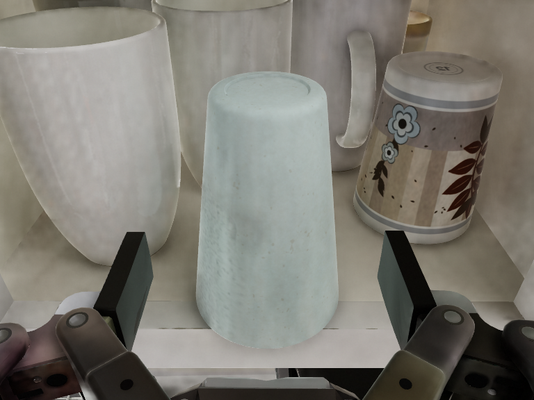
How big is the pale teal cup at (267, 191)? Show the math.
Real span ≈ 14.2 cm
Edge pixels: (267, 71), (267, 348)
Apparent span = 348 - 71 = 277 px
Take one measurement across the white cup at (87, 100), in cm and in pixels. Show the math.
Real span ≈ 16.1 cm
Edge pixels: (77, 7), (105, 265)
Apparent span = √((105 - 77)² + (265 - 7)²) = 260 px
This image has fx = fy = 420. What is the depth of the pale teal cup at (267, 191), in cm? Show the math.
Distance from the camera = focal length × real span / apparent span = 420 × 14.2 / 277 = 21.5 cm
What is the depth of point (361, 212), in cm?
32.0
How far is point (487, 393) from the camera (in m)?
0.113
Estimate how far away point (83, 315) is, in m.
0.114
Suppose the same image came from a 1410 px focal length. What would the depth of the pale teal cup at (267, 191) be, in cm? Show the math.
Distance from the camera = focal length × real span / apparent span = 1410 × 14.2 / 277 = 72.3 cm
